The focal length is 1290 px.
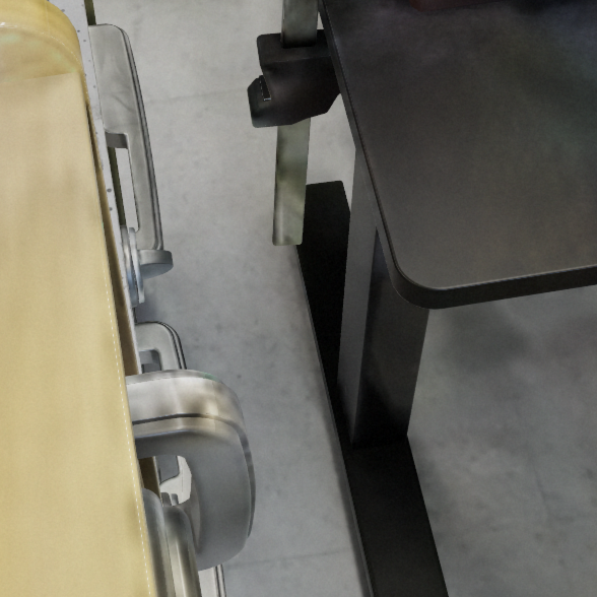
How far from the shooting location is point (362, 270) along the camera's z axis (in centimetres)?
107.0

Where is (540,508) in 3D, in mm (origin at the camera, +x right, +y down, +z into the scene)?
(241, 208, 1313)

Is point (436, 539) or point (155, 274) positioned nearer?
point (155, 274)

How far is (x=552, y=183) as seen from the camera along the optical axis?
57.2cm

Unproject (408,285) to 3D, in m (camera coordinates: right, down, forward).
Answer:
(0.046, -0.005, 0.545)

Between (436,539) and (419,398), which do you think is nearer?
(436,539)

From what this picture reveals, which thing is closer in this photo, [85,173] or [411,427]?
[85,173]

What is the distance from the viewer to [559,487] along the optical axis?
4.347ft

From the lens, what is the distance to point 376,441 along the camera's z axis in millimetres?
1290

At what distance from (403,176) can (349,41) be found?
0.275 feet

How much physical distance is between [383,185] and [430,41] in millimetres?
90

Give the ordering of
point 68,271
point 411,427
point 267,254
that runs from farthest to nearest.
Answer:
point 267,254 > point 411,427 > point 68,271

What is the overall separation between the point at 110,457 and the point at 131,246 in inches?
23.66

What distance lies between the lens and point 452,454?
1342 mm

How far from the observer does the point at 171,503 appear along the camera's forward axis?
733 millimetres

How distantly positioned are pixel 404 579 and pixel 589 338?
359 millimetres

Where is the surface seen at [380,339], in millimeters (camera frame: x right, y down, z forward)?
(70, 35, 1122)

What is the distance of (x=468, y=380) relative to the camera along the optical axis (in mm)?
1389

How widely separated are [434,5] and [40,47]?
1.255 ft

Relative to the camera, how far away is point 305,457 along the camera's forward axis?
1.34m

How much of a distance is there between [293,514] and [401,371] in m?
0.22

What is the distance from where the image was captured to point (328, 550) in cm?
128.5

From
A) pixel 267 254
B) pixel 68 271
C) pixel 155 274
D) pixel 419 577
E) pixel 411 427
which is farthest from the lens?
pixel 267 254
